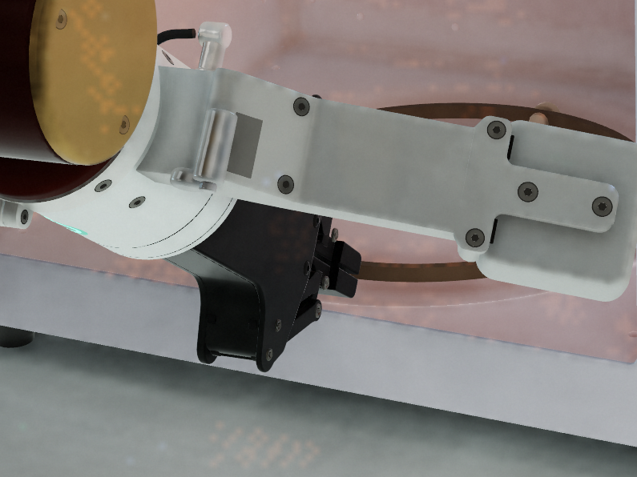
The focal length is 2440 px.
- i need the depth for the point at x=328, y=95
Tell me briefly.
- Roughly 43.9 in from the viewpoint.
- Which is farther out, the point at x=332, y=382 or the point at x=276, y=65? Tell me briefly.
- I think the point at x=276, y=65.
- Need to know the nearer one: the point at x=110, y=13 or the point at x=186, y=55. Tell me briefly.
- The point at x=110, y=13 is in front.
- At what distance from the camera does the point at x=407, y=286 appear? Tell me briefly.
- About 36.9 in from the camera.
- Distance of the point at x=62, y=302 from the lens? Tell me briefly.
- It's 37.7 in away.
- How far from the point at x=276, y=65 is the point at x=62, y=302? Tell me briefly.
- It comes to 9.5 in.
